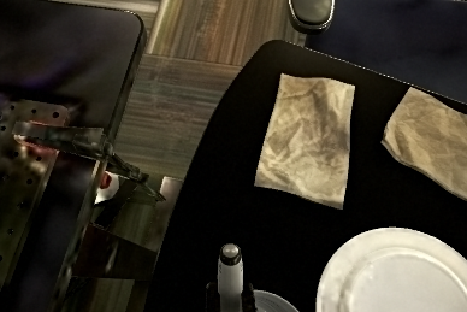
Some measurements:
Operator: What distance along the pointing axis separates the jaws from the beige rectangular sheet at <444, 140> (centimeters)? Roughly is fine.
Robot: 26 centimetres
Operator: how much to nudge the hand left or right for the beige rectangular sheet at <444, 140>
Measure in centimeters. Roughly is fine.
Robot: right 28 centimetres
Operator: What vertical correction in the tool frame aligns the tool tip with the beige rectangular sheet at <444, 140> (centimeters)? Roughly is fine.
Robot: up 7 centimetres
